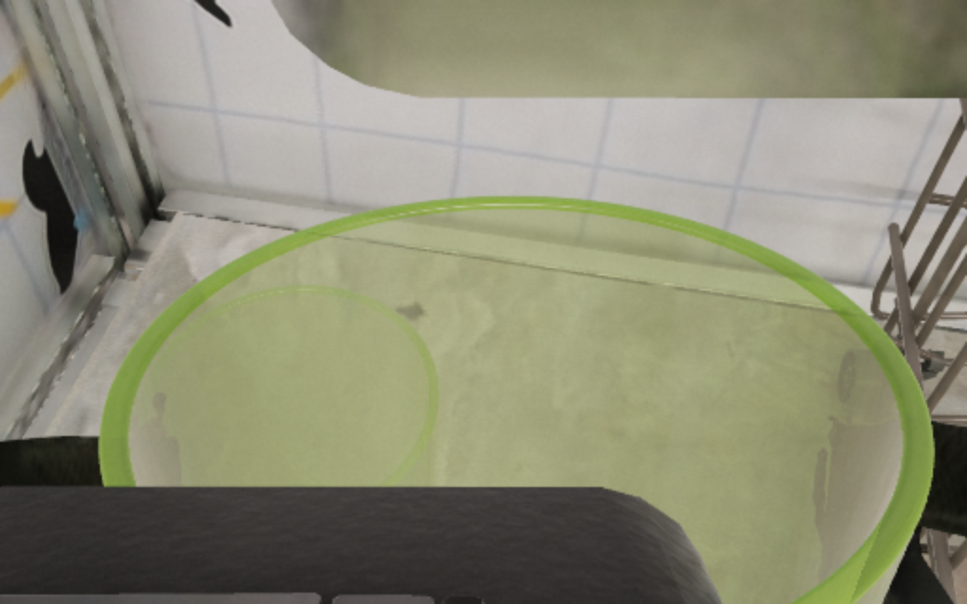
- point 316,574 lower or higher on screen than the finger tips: Lower
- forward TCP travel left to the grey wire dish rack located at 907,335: 22.2 centimeters
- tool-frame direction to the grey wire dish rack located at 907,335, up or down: Down
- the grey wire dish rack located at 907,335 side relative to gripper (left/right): Right
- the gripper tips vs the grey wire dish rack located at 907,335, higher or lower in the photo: Lower
